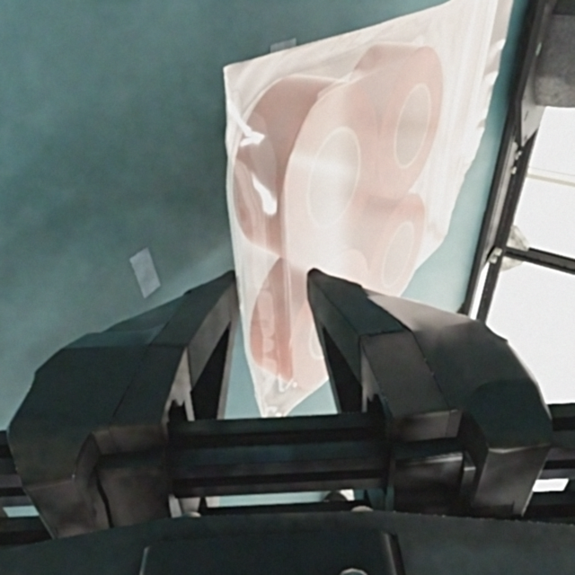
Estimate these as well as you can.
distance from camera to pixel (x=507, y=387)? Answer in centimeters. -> Around 8.1 cm.
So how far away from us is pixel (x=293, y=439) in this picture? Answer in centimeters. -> The depth is 9.2 cm.
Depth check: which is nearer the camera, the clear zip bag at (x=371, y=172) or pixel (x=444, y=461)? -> Pixel (x=444, y=461), by the look of it.
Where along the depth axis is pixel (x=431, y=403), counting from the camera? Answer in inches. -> Around 3.2 in.
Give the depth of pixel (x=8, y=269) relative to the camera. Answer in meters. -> That's 0.124 m.
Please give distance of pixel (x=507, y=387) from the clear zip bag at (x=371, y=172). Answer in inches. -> Around 4.6 in, point to point.
